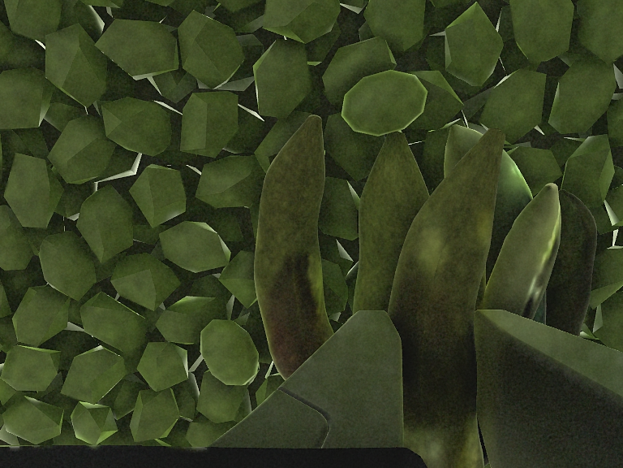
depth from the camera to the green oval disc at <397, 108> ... 0.097 m.
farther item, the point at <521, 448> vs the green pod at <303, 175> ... The green pod at <303, 175>.
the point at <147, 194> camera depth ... 0.109 m.
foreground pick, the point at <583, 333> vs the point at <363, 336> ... The point at <363, 336>.
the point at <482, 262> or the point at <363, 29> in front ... The point at <482, 262>.
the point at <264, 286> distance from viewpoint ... 0.105 m.
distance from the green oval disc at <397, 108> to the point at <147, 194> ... 0.044 m.
